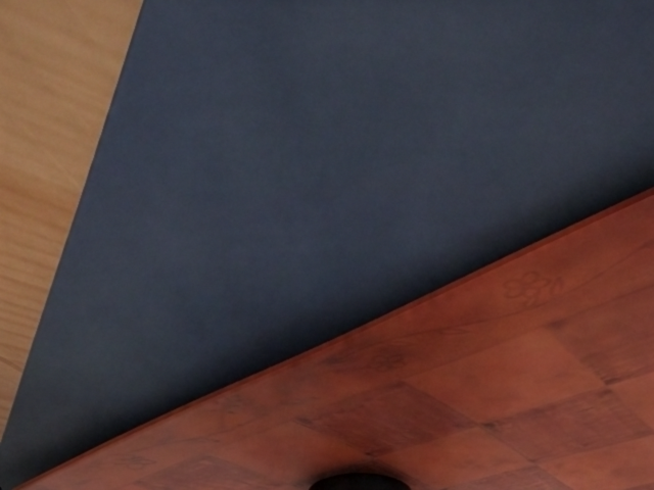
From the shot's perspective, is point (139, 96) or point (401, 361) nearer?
point (139, 96)

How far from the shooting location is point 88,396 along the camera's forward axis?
0.13 meters

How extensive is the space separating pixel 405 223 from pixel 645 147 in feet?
0.11

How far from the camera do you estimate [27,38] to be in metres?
0.07

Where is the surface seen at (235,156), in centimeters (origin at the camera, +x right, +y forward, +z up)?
(-1.2, 8.1, 1.2)

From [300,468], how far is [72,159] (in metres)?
0.10

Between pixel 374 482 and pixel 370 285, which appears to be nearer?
pixel 370 285

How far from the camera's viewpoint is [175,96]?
7.4cm

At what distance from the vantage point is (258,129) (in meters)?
0.08

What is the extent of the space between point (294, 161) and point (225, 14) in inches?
0.86

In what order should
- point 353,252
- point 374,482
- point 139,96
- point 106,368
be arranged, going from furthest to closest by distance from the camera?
point 374,482
point 106,368
point 353,252
point 139,96

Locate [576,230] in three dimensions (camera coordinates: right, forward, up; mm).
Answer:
(35, 83, 2)

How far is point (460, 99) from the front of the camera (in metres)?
0.07

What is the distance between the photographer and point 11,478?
170 mm

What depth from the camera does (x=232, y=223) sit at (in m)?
0.09

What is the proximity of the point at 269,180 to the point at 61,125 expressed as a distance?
1.13 inches

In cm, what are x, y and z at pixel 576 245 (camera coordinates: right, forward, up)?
(3.6, 8.5, 0.0)

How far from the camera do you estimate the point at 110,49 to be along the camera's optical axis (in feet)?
0.23

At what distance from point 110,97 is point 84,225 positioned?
0.02 metres

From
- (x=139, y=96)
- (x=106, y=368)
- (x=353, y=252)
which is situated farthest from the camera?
(x=106, y=368)

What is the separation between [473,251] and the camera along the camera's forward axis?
9.4 centimetres

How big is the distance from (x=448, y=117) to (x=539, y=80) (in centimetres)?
1.1

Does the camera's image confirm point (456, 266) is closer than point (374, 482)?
Yes
